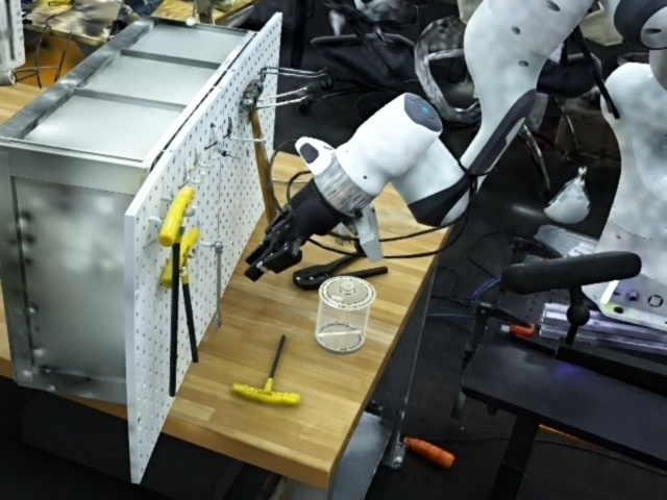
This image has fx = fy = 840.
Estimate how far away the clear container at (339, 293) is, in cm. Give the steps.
Actual size: about 9.3 cm
Edge pixels: (318, 293), (376, 293)
Apparent size = 376 - 318 = 58 px
Distance from the camera = focal length * actual size / apparent size = 840 * 9.3 / 58 = 134.7 cm
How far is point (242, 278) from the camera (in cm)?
152.8
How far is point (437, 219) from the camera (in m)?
1.19
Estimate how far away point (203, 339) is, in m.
1.37
